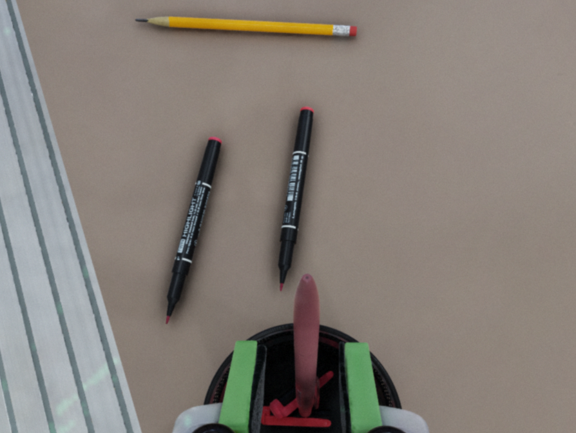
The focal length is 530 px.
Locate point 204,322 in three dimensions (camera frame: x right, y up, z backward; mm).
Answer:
(-51, -65, -324)

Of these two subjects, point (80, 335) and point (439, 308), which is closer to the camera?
point (439, 308)

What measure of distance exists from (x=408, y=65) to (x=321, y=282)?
167mm

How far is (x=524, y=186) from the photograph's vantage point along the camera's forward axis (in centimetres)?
34.5

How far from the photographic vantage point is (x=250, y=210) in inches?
13.60

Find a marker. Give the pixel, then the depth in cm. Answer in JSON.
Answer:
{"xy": [297, 160], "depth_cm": 34.4}

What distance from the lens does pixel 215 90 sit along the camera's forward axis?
374mm

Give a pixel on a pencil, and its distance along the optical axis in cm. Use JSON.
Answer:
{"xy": [310, 29], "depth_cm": 38.0}

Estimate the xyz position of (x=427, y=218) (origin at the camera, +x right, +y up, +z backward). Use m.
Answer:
(0.089, -0.001, -0.340)

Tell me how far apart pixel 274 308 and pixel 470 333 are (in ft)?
0.39

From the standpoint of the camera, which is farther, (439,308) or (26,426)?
(26,426)

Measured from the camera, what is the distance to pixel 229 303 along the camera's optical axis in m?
0.33

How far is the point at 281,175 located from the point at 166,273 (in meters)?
0.10

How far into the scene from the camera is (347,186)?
348 millimetres

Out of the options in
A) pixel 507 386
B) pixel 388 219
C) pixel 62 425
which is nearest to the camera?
pixel 507 386

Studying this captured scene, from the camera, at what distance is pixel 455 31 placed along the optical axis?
38.3 cm

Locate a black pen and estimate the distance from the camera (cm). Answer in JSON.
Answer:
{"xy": [186, 237], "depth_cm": 32.9}

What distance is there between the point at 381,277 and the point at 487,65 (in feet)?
0.56

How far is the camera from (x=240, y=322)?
0.32m

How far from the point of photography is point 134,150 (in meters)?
0.36
